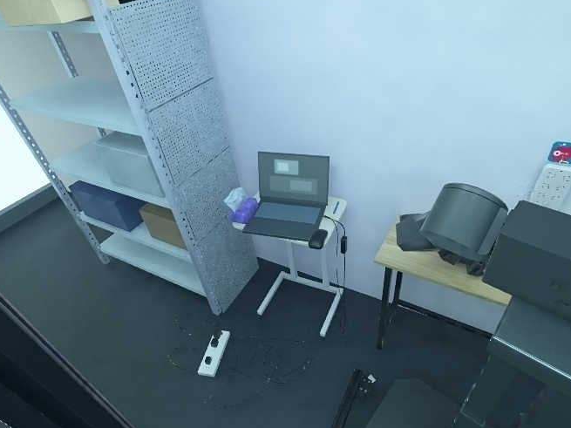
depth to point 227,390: 168 cm
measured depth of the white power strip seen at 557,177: 106 cm
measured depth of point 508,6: 90 cm
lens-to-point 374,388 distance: 160 cm
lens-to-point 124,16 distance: 110 cm
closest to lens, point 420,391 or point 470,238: point 470,238
